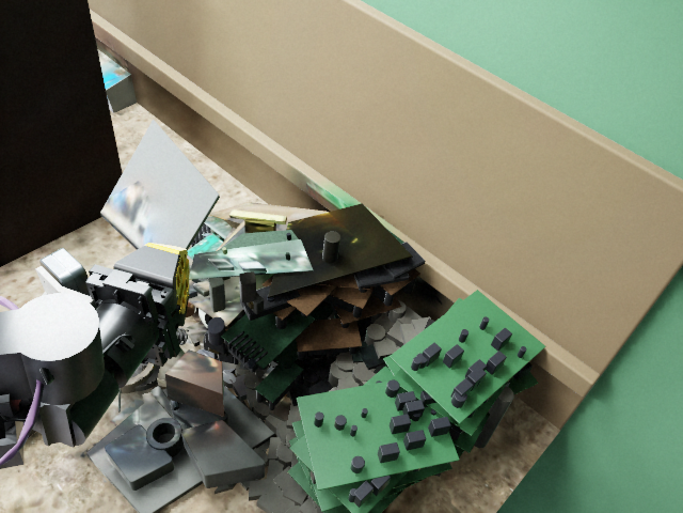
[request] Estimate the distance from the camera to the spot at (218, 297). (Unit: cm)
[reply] roughly 83.6 centimeters
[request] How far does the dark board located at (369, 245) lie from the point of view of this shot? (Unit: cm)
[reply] roughly 85.7 centimeters
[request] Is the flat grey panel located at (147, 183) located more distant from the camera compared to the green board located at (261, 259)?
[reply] nope
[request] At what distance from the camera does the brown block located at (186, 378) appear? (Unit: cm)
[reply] roughly 78.7 centimeters
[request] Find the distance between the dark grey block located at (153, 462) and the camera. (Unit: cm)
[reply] roughly 79.1 centimeters
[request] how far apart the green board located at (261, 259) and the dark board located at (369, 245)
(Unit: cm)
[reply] roughly 13.7 centimeters
